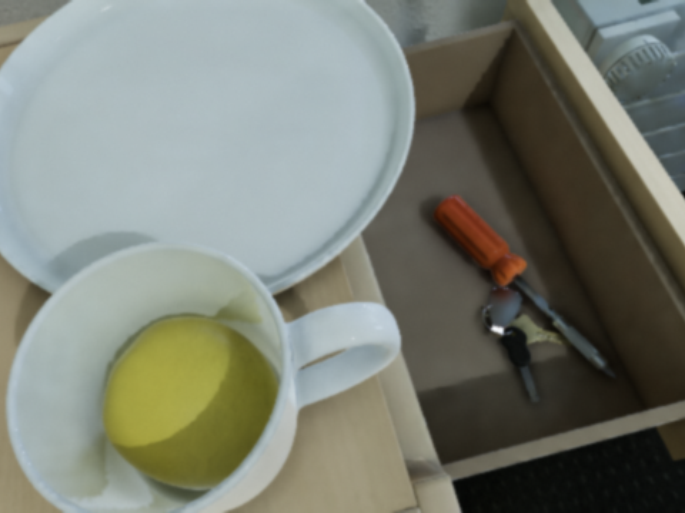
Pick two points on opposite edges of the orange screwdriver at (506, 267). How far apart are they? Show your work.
True span ≈ 18.8 cm
Endpoints: (441, 202), (614, 376)
Apparent span = √((614 - 441)² + (376 - 202)²) = 245 px
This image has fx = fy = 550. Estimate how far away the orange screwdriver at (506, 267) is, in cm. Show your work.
Distance = focal length · true span / apparent span = 550 · 18.8 / 245 = 42.2 cm
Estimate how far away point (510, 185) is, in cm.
50.4
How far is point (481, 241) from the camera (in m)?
0.45
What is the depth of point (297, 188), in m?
0.31
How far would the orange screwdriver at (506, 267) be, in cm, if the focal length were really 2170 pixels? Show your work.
Distance = focal length · true span / apparent span = 2170 · 18.8 / 245 = 166.5 cm
